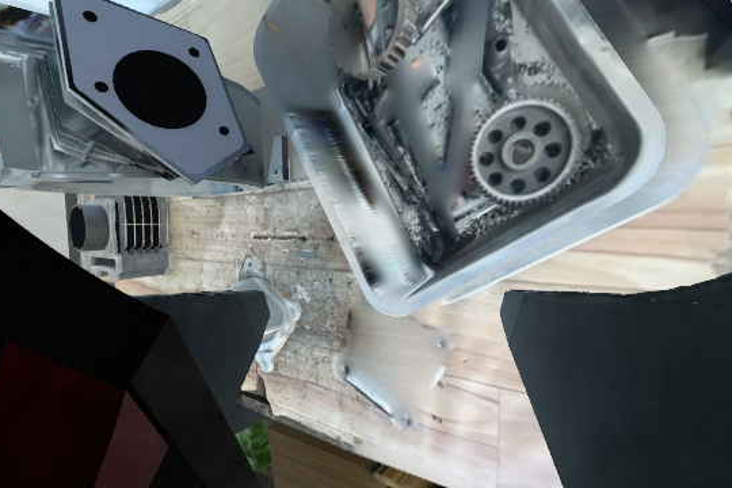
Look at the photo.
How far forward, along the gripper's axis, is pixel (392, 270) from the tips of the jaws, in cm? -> approx. 12.9 cm
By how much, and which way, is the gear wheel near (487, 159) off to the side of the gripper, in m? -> 0.066 m right
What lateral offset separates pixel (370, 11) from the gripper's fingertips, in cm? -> 1.7 cm left
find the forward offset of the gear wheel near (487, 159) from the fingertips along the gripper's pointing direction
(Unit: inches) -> approx. 5.6 in
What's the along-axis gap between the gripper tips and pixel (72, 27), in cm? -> approx. 16.3 cm
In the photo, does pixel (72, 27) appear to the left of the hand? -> yes
